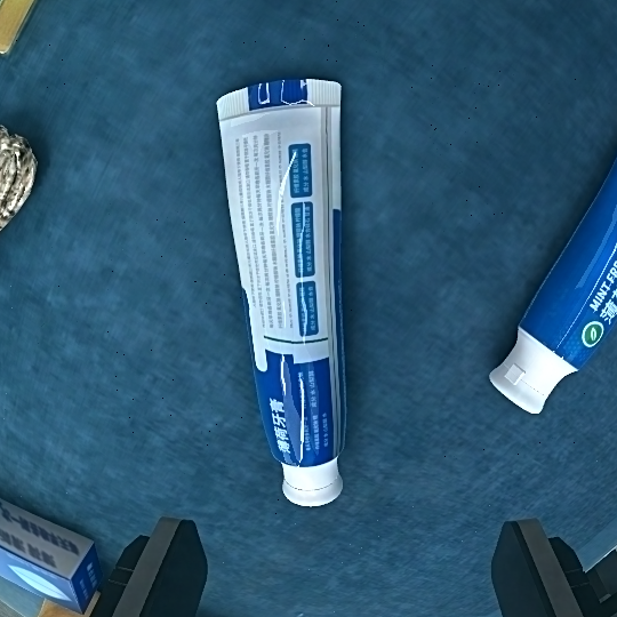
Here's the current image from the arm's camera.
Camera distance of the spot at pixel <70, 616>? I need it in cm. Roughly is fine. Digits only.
26
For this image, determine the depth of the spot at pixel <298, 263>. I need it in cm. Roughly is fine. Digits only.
17
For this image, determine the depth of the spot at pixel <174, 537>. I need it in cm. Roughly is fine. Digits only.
8
